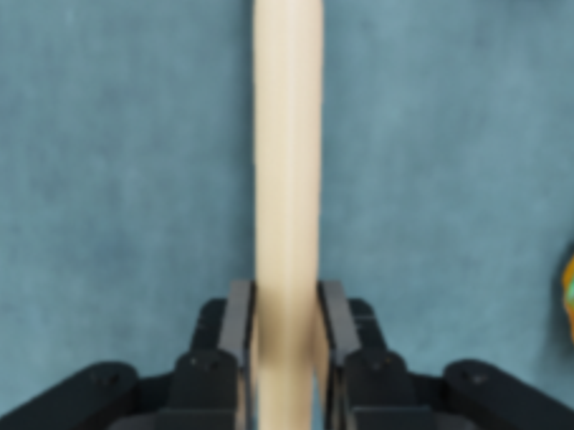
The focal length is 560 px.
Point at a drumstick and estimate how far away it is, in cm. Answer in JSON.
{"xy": [292, 79], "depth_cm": 11.8}
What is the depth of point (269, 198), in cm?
12.7
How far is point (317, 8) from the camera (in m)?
0.116
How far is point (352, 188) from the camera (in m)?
0.180
